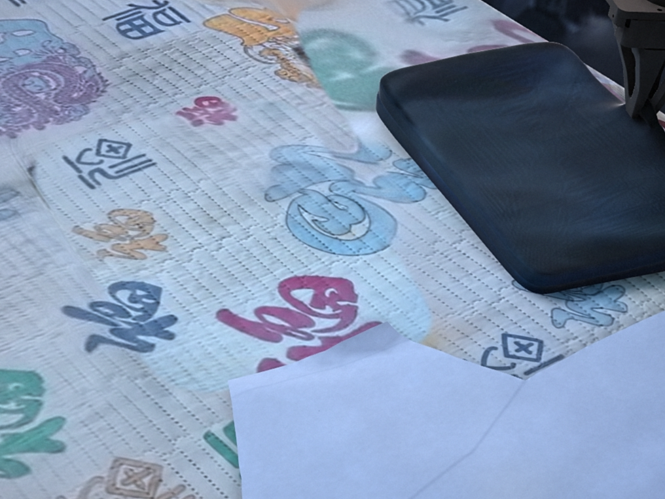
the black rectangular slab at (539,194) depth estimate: 1.43m.
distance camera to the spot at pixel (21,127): 1.51m.
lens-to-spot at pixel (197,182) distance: 1.46m.
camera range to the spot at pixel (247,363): 1.31m.
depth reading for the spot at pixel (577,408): 1.28m.
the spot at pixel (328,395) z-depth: 1.26m.
